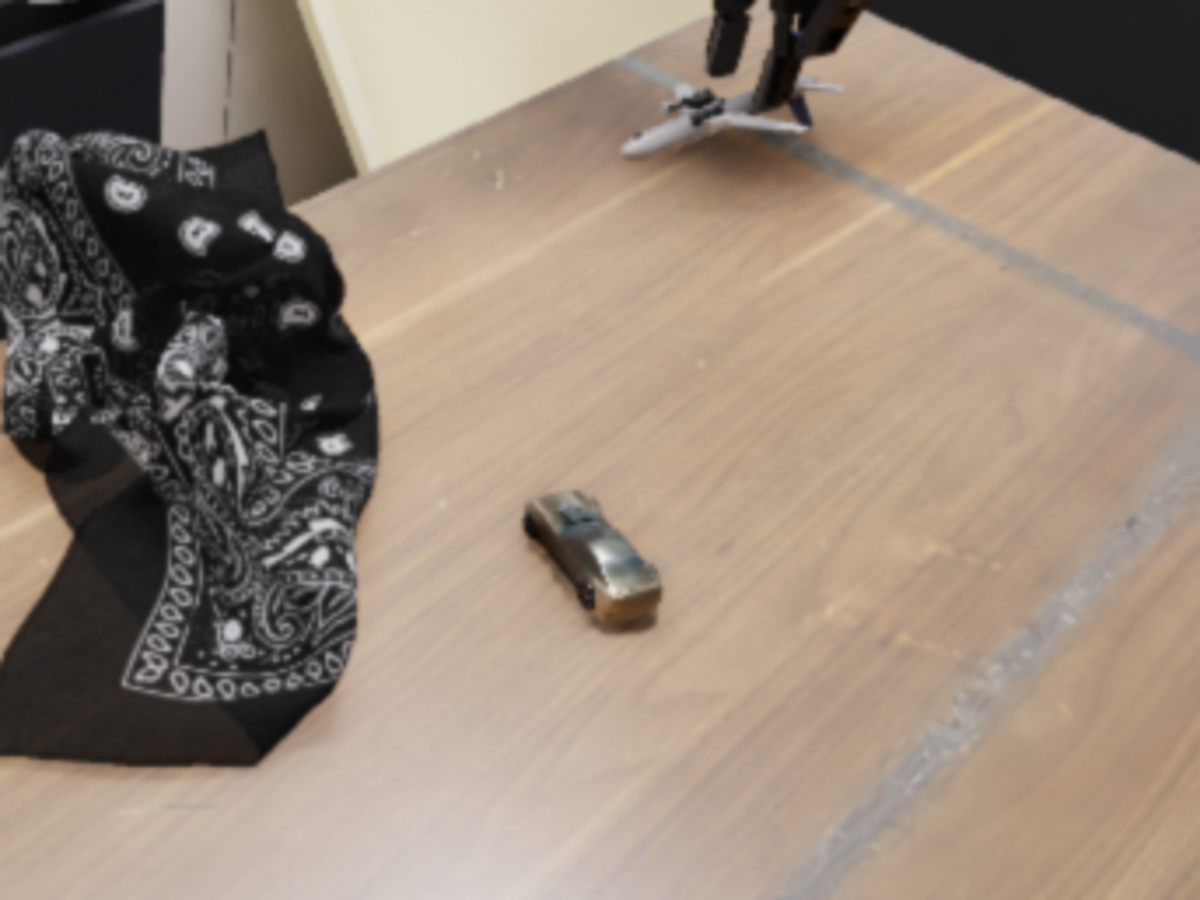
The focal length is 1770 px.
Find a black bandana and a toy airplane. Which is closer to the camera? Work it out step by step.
Black bandana: at (145, 649), depth ≈ 73.0 cm
Toy airplane: at (694, 124), depth ≈ 107.4 cm
Comparison: 73.0 < 107.4
Closer to the camera: black bandana
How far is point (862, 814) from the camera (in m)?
0.718
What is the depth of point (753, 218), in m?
1.045
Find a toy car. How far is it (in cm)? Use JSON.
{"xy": [582, 537], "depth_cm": 78.6}
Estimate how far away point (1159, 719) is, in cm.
77.9
